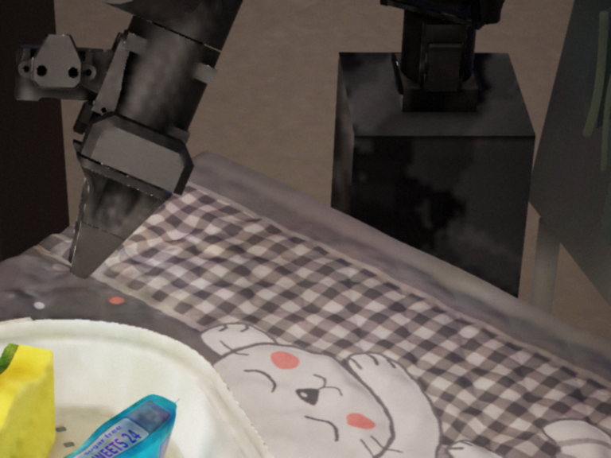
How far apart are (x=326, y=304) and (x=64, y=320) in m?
0.20

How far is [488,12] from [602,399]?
400 millimetres

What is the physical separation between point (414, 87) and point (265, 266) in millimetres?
272

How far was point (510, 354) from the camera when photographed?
4.544 ft

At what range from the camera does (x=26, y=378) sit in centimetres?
121.8

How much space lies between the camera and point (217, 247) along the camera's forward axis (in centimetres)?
147.8

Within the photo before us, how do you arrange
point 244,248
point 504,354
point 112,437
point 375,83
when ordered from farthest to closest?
point 375,83 > point 244,248 > point 504,354 > point 112,437

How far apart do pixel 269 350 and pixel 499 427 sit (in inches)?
6.23

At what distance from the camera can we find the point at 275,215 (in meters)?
1.52

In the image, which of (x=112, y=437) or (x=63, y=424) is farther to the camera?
(x=63, y=424)

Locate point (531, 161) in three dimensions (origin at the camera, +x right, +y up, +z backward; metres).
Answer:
(0.174, 0.053, -1.662)

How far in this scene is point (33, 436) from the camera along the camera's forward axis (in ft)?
4.03

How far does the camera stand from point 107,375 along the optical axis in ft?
4.29

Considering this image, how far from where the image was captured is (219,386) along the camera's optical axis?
49.57 inches

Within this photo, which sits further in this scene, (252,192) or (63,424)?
(252,192)

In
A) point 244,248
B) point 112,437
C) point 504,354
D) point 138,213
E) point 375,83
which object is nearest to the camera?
point 112,437

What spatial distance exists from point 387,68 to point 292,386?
461 millimetres

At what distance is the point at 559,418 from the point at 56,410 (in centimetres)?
30.9

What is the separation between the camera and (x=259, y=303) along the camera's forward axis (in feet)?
4.67

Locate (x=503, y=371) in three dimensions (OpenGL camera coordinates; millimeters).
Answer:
(126, -91, -1367)

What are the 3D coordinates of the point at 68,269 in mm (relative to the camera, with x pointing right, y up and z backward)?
(-160, -27, -1448)

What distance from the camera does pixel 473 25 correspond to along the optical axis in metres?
1.63

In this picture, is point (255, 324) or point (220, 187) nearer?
point (255, 324)
